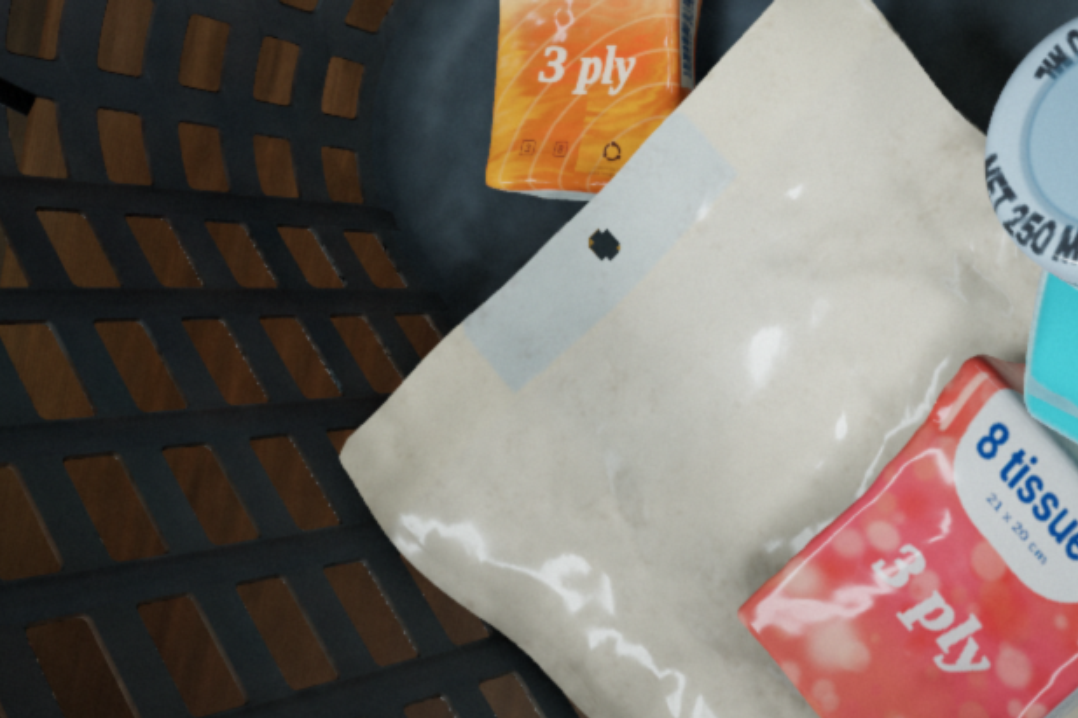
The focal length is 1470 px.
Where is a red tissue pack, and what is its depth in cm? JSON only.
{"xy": [1003, 540], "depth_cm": 26.3}
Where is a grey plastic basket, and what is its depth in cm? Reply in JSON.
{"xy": [414, 126], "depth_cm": 43.5}
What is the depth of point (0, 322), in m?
0.308
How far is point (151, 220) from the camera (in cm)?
54.4
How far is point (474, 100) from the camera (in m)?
0.428
